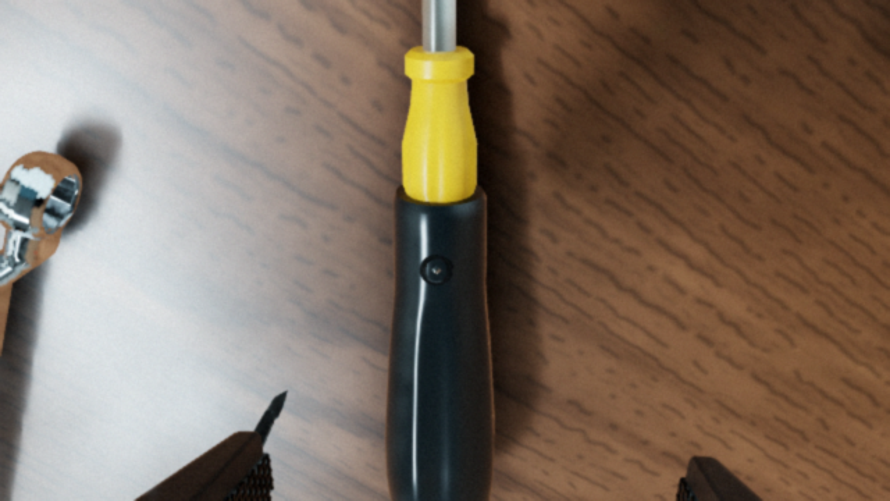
(1) If I wanted my jaws lined up with the spot at x=278, y=279, how far would I slide sideways? A rough figure will do.
Solution: 4 cm left
(2) Which one is less far from the gripper tips: the black screwdriver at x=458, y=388 or the spot at x=9, y=138?
Solution: the black screwdriver
(3) What is the current distance between the fingertips and the spot at x=559, y=255? A rough figure will do.
Solution: around 6 cm
(4) Quick one: depth of the spot at x=278, y=279? A rough figure will do.
Solution: around 16 cm
